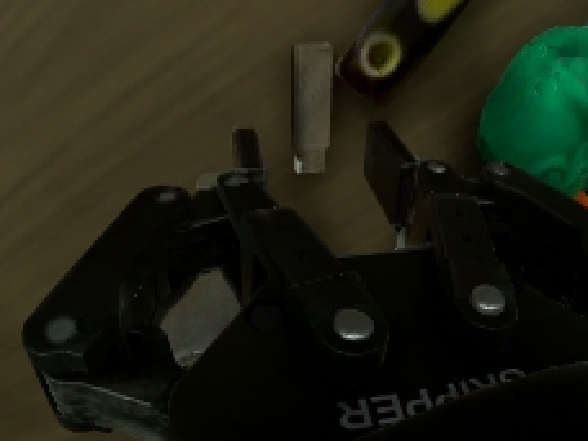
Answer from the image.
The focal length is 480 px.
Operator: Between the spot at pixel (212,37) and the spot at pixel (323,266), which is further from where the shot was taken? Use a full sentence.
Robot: Ranking the spot at pixel (323,266) and the spot at pixel (212,37) by depth, the farther comes out as the spot at pixel (212,37).
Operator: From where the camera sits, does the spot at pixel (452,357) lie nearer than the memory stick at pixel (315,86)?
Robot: Yes
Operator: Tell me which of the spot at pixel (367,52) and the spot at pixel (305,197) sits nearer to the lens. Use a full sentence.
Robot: Between the spot at pixel (367,52) and the spot at pixel (305,197), the one closer to the camera is the spot at pixel (367,52).
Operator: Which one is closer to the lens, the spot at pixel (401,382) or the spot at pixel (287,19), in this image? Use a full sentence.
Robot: For the spot at pixel (401,382) versus the spot at pixel (287,19), closer to the camera is the spot at pixel (401,382).
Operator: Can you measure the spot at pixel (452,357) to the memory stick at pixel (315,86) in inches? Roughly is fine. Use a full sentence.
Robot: distance from the spot at pixel (452,357) to the memory stick at pixel (315,86) is roughly 5 inches
